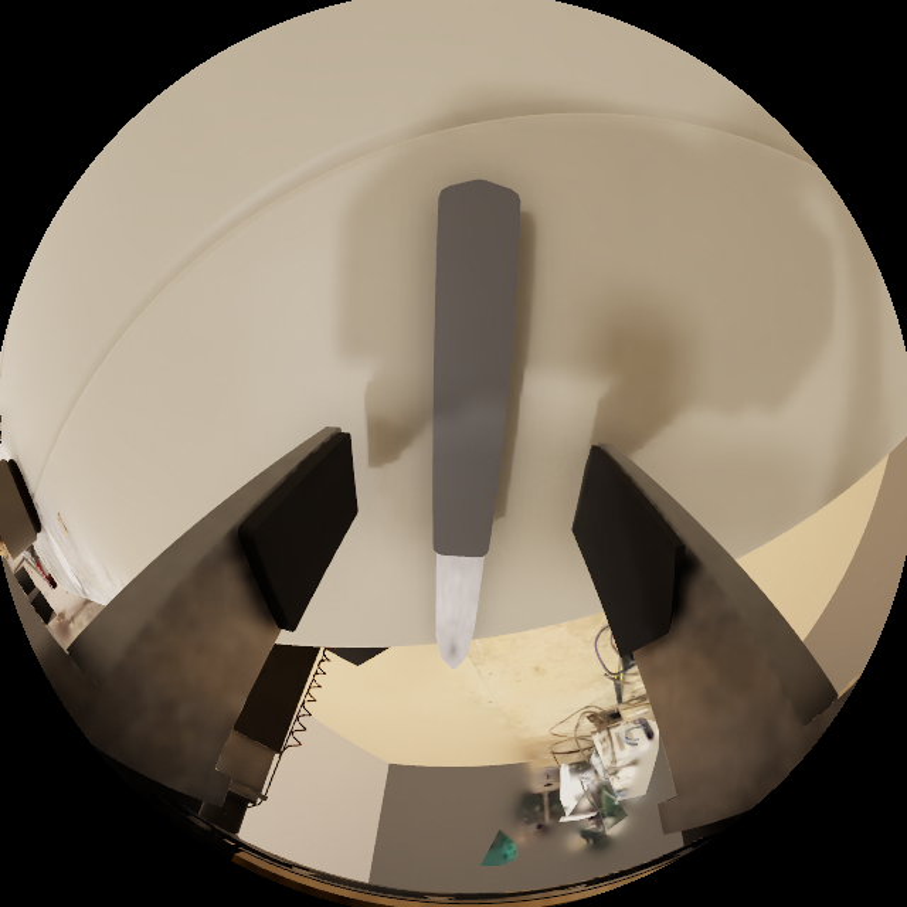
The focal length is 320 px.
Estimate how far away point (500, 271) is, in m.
0.060
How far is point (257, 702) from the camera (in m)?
0.509
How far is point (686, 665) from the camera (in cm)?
2.8
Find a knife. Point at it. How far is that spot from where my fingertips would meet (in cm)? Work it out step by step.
Where the fingertips would meet: pixel (467, 482), depth ≈ 7.7 cm
Knife: pixel (462, 413), depth ≈ 7.3 cm
Forward = object depth - fingertip depth = 7.3 - 7.7 = -0.4 cm
Right of the fingertips ≈ -0.1 cm
Down from the fingertips ≈ -1.6 cm
Distance = sqrt(forward^2 + right^2 + down^2) = sqrt((-0.4)^2 + (-0.1)^2 + (-1.6)^2) = 1.7 cm
